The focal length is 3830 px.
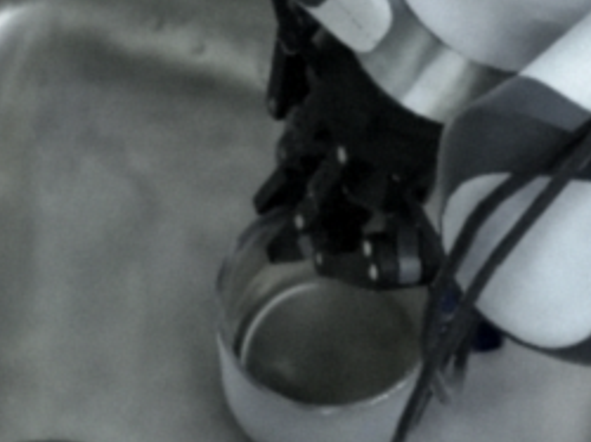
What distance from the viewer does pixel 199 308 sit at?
1.63 metres

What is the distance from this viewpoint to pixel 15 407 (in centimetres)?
161.5

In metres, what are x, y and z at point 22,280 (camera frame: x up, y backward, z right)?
(-0.025, -1.634, -0.116)

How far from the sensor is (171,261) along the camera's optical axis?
1.64 metres

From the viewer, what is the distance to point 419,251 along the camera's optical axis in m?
1.46

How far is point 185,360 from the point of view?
162.3 cm

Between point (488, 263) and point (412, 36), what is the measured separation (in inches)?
6.22

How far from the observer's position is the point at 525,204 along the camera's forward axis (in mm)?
1227

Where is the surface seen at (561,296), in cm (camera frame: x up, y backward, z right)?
(-2.4, -123.5, 8.6)

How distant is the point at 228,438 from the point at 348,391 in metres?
0.06

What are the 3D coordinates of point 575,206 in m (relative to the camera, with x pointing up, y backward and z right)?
(0.005, -1.216, 0.089)

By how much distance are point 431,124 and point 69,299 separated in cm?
28.5

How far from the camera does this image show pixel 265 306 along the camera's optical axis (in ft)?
5.31

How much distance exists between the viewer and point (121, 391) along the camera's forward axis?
1.62 metres

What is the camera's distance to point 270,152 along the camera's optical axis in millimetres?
1650
